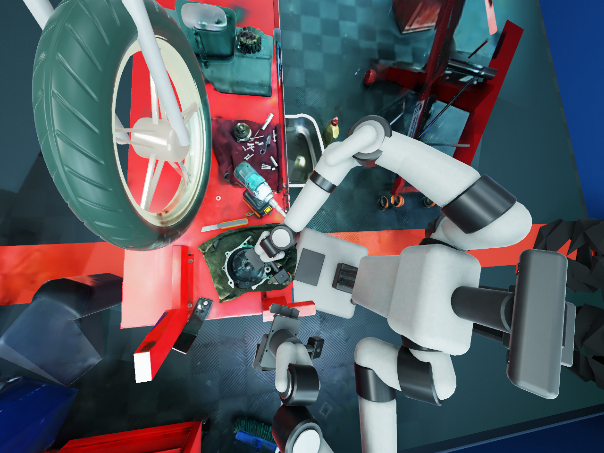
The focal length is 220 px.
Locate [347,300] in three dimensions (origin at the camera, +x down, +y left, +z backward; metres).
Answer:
(0.462, -0.280, -1.372)

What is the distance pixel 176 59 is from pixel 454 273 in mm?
822

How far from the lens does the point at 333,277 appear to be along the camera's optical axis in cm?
137.9

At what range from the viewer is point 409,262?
481mm

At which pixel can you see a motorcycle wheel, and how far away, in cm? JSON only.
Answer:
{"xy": [90, 176], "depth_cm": 35.2}

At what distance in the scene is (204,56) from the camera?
2.895ft

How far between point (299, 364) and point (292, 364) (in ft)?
0.05

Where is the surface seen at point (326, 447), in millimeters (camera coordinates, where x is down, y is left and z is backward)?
(350, -39, -350)

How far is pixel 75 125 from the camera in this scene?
0.32m

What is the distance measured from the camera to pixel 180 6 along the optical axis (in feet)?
2.99

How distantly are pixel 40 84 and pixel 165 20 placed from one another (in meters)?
0.30

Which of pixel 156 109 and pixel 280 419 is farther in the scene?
pixel 156 109

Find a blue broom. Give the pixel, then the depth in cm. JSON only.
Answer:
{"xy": [253, 440], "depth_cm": 126.4}

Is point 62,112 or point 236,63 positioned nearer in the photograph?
point 62,112

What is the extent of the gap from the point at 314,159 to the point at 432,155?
133.2 centimetres

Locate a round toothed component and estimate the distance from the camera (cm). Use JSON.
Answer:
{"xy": [250, 46], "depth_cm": 94.0}

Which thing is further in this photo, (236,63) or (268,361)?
(236,63)

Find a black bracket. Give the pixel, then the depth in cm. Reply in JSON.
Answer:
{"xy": [190, 333], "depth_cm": 79.1}

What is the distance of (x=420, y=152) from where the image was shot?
1.276 feet

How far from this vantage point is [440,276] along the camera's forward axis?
0.41m

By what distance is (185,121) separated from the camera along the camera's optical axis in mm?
678
